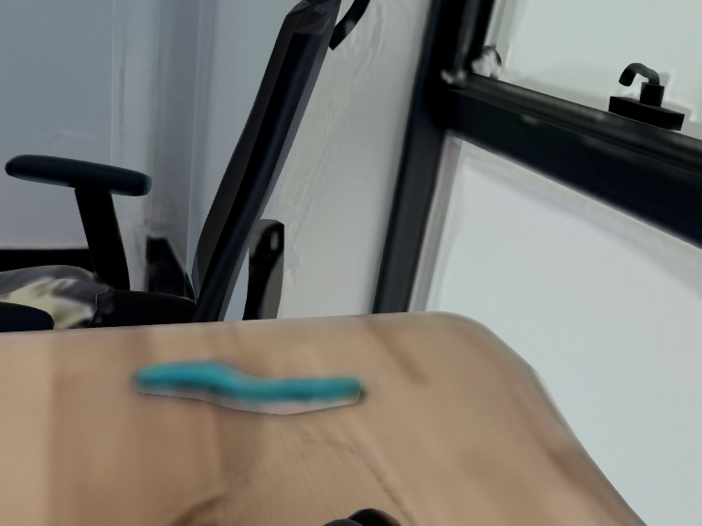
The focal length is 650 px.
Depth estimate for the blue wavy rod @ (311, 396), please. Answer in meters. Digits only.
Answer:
0.510
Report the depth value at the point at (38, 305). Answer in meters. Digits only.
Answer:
1.033
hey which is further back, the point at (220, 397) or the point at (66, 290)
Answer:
point at (66, 290)
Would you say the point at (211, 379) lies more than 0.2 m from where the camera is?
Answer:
yes
